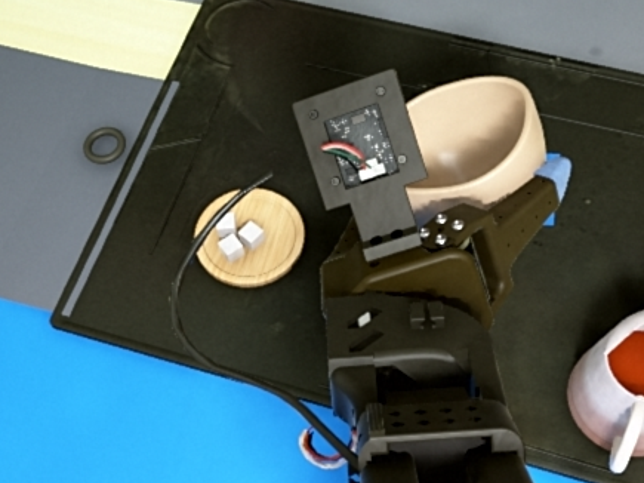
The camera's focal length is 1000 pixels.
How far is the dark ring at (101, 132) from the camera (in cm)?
59.5
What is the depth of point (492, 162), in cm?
50.1
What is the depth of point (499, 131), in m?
0.492
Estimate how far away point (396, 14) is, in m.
0.635
